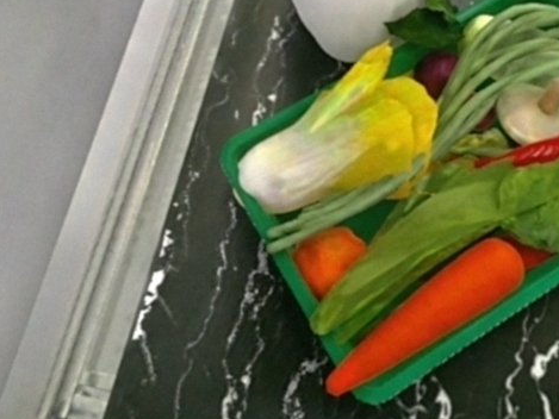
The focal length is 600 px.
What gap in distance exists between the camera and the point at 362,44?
540mm

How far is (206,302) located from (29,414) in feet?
0.626

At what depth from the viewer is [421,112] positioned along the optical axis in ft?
1.523

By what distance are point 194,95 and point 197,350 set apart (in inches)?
10.30

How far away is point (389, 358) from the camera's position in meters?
0.455

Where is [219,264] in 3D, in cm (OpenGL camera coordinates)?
(-5.2, -4.8, -56.8)

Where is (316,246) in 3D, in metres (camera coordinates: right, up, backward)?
(0.032, -0.029, -0.495)

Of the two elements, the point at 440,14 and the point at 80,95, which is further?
the point at 80,95

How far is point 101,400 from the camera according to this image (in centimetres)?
56.9

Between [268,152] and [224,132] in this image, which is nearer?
[268,152]

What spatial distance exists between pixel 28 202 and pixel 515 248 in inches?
16.35

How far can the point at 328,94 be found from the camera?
50.6 centimetres

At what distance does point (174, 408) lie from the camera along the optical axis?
0.545 m

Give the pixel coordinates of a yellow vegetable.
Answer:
[334, 136]

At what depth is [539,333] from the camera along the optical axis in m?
0.518

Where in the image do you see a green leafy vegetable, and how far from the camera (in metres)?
(438, 218), 0.480 metres

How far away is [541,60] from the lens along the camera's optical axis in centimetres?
50.9

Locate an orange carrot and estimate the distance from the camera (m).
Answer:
(457,282), 0.454 m

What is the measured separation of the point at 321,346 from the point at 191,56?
0.336 metres
